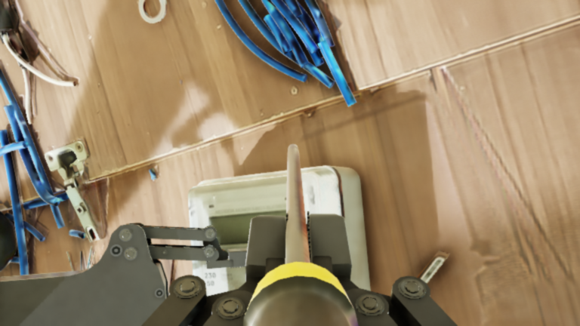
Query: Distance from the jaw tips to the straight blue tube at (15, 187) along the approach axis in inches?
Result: 10.7
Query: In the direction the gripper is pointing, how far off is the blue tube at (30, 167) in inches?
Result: 10.6
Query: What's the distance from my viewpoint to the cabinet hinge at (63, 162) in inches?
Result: 17.9
